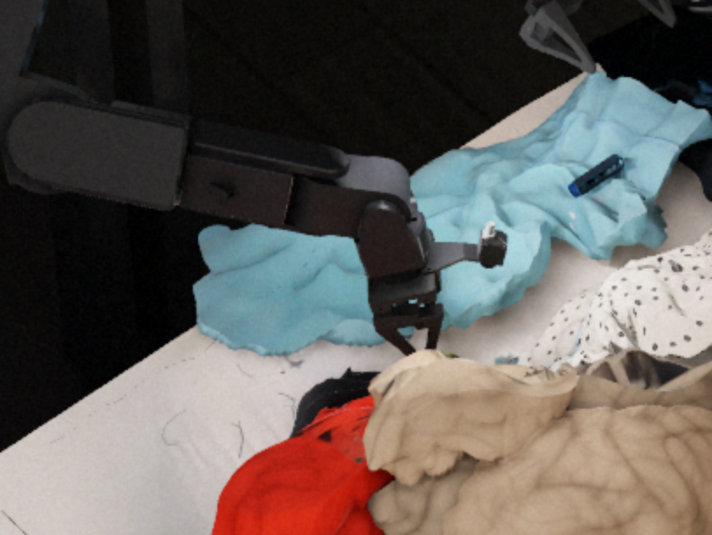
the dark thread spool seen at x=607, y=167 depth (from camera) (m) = 4.58
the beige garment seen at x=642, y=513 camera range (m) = 4.19
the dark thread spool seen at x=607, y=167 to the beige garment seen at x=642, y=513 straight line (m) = 0.51
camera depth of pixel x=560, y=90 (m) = 4.77
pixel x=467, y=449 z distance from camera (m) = 4.21
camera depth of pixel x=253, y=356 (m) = 4.52
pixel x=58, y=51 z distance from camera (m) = 4.79
